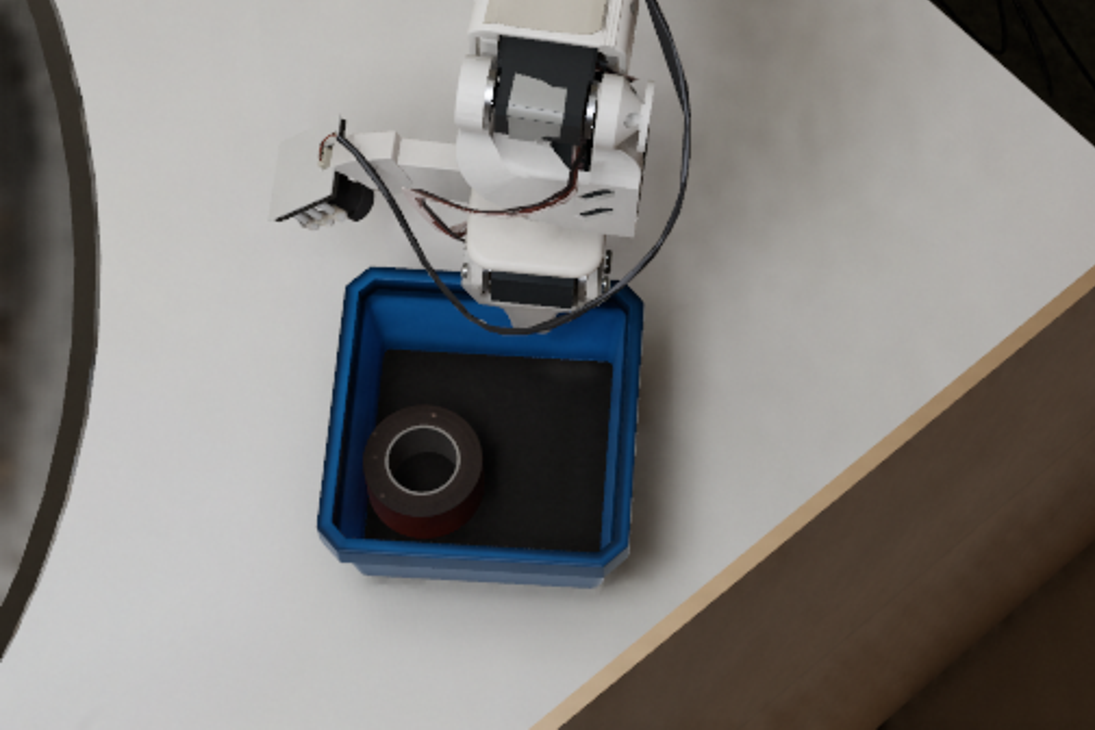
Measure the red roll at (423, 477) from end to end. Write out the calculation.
Real size: about 5.0 cm
Edge pixels: (423, 404), (423, 538)
Apparent size = 538 - 404 = 134 px
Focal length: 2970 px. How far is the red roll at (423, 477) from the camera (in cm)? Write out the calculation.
Distance from the camera = focal length * real size / apparent size = 2970 * 5.0 / 134 = 110.8 cm
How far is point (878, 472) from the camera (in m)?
0.687
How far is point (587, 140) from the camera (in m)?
0.999
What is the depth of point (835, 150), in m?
1.213
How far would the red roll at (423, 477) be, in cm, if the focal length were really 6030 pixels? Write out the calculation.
Distance from the camera = focal length * real size / apparent size = 6030 * 5.0 / 134 = 225.0 cm
